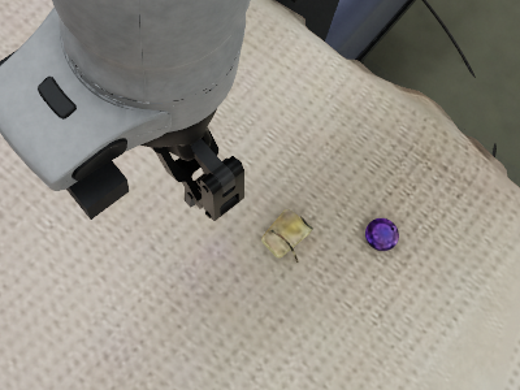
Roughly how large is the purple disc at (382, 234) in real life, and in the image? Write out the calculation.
Actual size ≈ 2.8 cm
Edge pixels: (365, 234), (398, 234)
Size in pixels = 398 − 365 = 33 px
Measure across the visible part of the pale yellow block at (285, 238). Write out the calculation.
Actual size ≈ 3.9 cm
Edge pixels: (276, 257), (297, 215)
Size in pixels = √((297 − 276)² + (257 − 215)²) = 47 px
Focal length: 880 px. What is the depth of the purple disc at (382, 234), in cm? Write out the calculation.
Depth = focal length × actual size ÷ size in pixels = 880 × 2.8 ÷ 33 = 74.7 cm
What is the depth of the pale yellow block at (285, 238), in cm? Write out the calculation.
Depth = focal length × actual size ÷ size in pixels = 880 × 3.9 ÷ 47 = 73.0 cm
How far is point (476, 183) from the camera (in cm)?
75.2
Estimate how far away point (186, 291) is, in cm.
67.4
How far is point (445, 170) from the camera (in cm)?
75.2
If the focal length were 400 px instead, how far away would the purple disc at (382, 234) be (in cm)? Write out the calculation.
Depth = focal length × actual size ÷ size in pixels = 400 × 2.8 ÷ 33 = 33.9 cm
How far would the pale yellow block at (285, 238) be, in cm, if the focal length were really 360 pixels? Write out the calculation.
Depth = focal length × actual size ÷ size in pixels = 360 × 3.9 ÷ 47 = 29.9 cm
